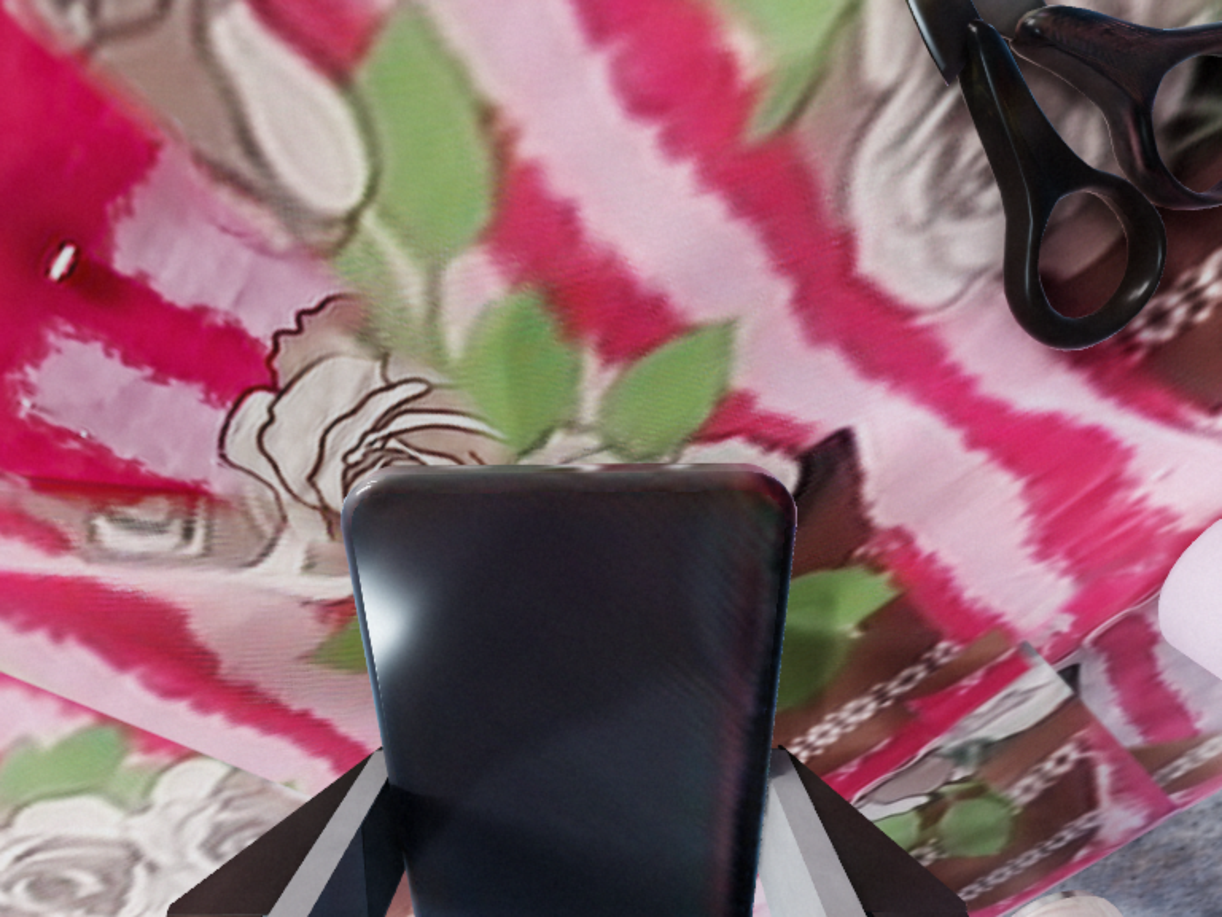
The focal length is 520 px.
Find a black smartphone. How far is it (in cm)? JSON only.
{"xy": [592, 709], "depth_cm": 9.8}
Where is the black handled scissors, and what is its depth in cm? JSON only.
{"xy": [1119, 59], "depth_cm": 10.1}
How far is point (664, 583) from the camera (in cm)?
8.9
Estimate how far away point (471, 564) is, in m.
0.088
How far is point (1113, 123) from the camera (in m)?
0.110
